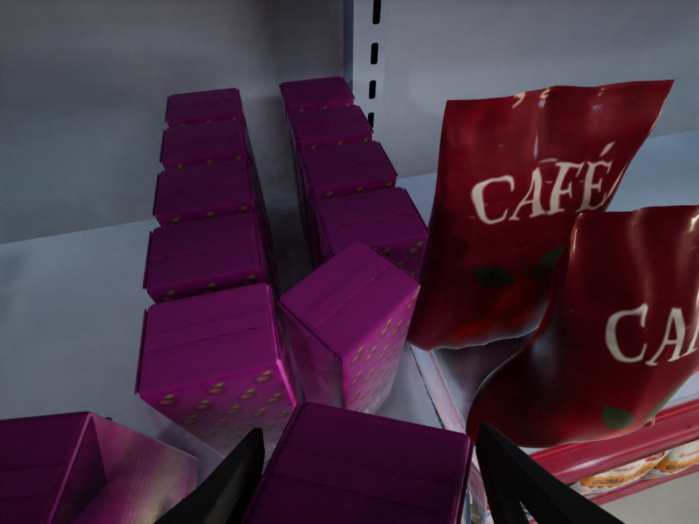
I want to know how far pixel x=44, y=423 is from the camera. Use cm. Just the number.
10.9
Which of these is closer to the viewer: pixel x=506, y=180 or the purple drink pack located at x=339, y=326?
purple drink pack located at x=339, y=326
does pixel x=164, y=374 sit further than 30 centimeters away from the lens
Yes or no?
No
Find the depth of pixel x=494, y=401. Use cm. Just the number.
22.5
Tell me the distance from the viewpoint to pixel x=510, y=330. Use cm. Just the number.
25.4
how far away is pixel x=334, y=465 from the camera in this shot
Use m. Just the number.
0.102
